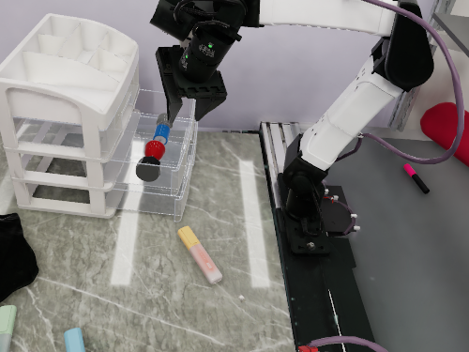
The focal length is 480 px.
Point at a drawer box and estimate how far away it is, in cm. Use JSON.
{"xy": [73, 74], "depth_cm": 78.7}
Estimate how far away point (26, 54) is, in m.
0.77
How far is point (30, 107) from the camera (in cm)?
71.9
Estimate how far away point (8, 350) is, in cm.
63.8
